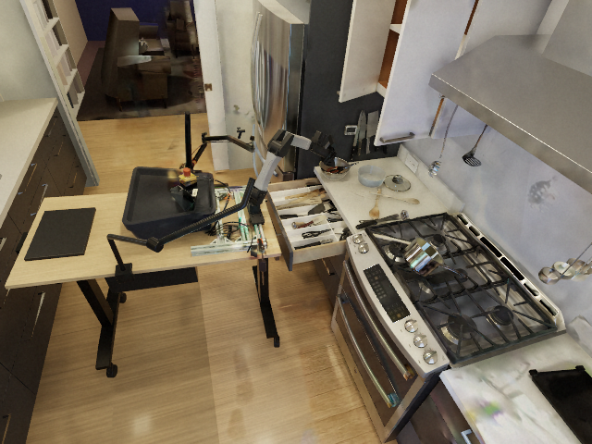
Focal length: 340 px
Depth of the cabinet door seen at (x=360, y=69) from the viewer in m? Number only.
1.84
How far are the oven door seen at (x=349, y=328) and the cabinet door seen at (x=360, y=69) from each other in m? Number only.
1.41
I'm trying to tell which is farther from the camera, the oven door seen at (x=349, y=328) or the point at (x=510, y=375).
oven door seen at (x=349, y=328)
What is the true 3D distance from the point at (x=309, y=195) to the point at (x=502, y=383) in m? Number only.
1.40
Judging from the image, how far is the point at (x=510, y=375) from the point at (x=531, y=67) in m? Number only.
1.11
